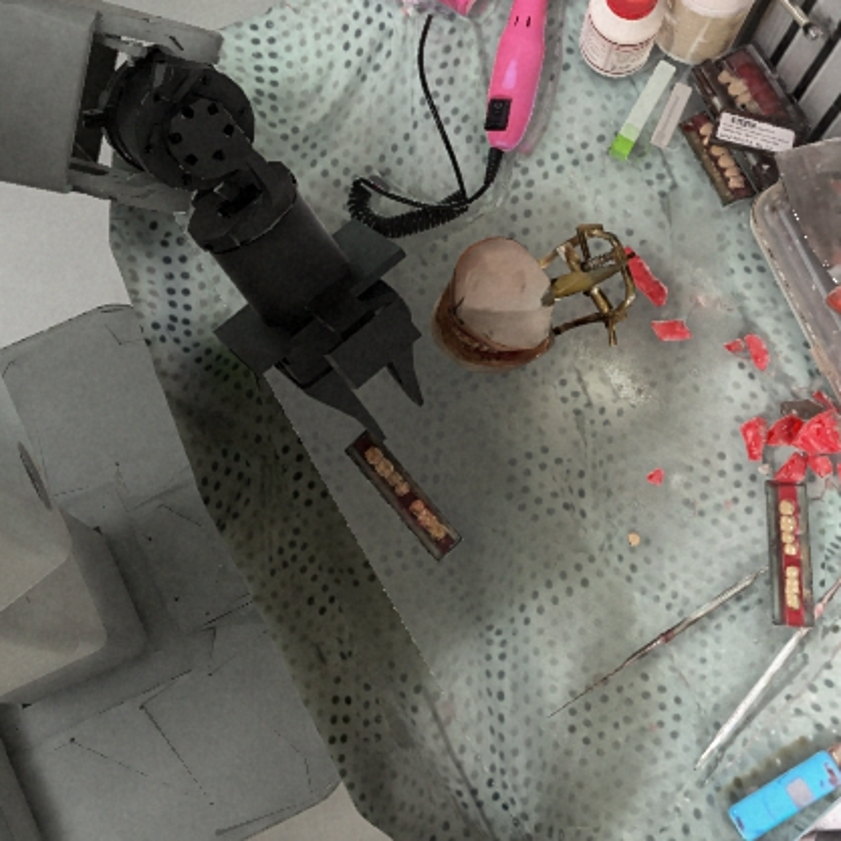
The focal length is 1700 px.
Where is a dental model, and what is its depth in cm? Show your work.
Location: (501, 335)
Opposite edges: (431, 314), (635, 285)
Size in pixels = √((635 - 431)² + (314 - 285)²) = 206 px
True size ≈ 12.5 cm
Distance from the camera = focal length · true size / size in pixels = 1700 · 12.5 / 206 = 103.2 cm
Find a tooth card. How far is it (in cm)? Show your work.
Location: (422, 519)
Opposite edges: (357, 439), (449, 550)
Size in pixels = √((449 - 357)² + (550 - 439)²) = 144 px
True size ≈ 8.6 cm
Distance from the camera = focal length · true size / size in pixels = 1700 · 8.6 / 144 = 101.5 cm
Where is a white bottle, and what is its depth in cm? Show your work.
Location: (614, 49)
Opposite edges: (585, 17), (653, 42)
Size in pixels = √((653 - 585)² + (42 - 17)²) = 72 px
True size ≈ 4.3 cm
Distance from the camera = focal length · true size / size in pixels = 1700 · 4.3 / 72 = 101.5 cm
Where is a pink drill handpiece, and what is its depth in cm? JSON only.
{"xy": [511, 73], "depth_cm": 104.1}
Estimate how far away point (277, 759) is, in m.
1.518
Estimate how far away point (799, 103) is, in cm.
107.3
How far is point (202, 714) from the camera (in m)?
1.521
